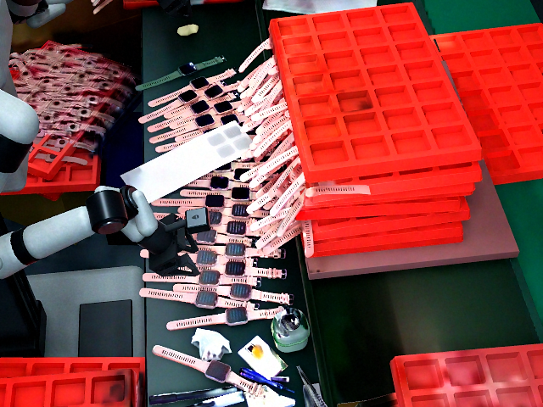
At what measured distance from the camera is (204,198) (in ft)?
6.091

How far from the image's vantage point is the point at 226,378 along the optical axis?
158.1cm

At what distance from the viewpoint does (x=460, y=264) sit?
1.757m

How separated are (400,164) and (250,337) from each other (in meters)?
0.459

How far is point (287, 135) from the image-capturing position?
1775 mm

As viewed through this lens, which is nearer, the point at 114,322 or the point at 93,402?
the point at 93,402

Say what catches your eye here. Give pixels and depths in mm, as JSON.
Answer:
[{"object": "pink watch", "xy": [242, 270], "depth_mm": 1728}, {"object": "empty red tray", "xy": [335, 75], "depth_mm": 1702}, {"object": "dark marker", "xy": [181, 397], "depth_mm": 1546}]

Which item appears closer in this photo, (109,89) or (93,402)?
(93,402)

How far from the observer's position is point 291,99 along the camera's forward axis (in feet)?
5.394

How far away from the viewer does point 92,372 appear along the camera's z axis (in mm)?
1650

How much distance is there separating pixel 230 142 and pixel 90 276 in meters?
0.730

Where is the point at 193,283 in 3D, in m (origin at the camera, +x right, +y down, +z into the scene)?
(-0.163, 0.168, 1.722)

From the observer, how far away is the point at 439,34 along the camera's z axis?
86.19 inches

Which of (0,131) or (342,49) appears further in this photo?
(342,49)

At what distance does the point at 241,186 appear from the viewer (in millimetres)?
1882

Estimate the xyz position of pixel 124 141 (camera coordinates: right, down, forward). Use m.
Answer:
(-0.475, -0.201, 2.655)

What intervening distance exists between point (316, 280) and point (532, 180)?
1.910ft

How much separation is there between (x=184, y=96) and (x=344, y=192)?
678mm
